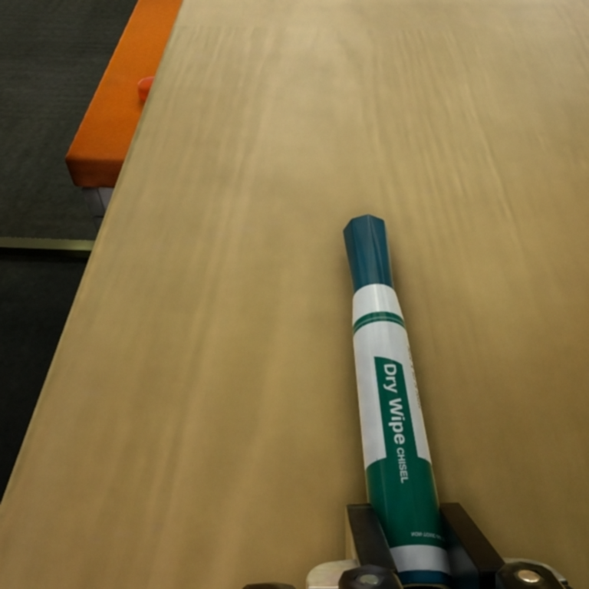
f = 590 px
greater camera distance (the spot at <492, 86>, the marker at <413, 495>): The spot at <492, 86>
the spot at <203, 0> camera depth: 14.6 in
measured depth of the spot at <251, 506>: 6.8 in
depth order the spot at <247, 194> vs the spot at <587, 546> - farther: The spot at <247, 194>
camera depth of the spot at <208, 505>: 6.8 in
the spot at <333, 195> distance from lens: 10.2 in
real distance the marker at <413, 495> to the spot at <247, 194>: 6.0 in
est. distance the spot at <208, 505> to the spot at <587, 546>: 4.2 in
